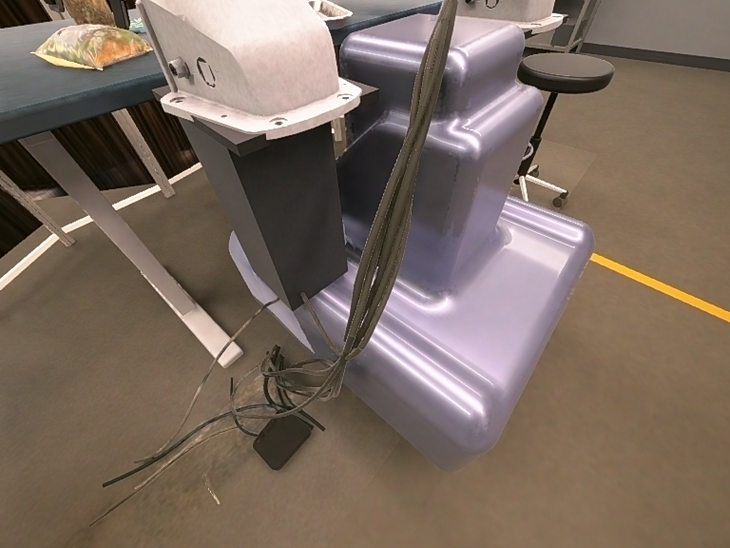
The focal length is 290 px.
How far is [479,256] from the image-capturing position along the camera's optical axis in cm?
62.3

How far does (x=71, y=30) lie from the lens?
1.448 ft

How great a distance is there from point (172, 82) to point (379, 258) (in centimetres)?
28.9

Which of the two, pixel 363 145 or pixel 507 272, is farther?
pixel 507 272

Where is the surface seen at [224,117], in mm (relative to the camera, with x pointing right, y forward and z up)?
(-130, 270, 145)

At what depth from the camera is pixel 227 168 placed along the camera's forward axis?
1.134 ft

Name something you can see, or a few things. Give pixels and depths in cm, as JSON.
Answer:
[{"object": "food packet", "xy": [116, 40], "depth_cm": 45.3}, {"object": "stool", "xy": [572, 73], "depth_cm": 94.2}]

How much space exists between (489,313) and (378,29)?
49.1 cm

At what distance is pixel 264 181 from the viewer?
35.9cm

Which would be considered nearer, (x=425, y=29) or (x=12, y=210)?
(x=425, y=29)

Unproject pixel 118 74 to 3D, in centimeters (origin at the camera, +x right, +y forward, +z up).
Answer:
(-35.0, 41.4, 28.2)

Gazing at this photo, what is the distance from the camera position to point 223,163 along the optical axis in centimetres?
34.4

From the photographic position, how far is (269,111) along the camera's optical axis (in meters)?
0.26

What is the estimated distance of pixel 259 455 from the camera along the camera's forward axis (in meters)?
0.72

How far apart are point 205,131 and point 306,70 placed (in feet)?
0.37

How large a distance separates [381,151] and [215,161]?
23.0 cm

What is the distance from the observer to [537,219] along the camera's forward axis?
704 mm

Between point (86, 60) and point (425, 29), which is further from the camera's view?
point (86, 60)
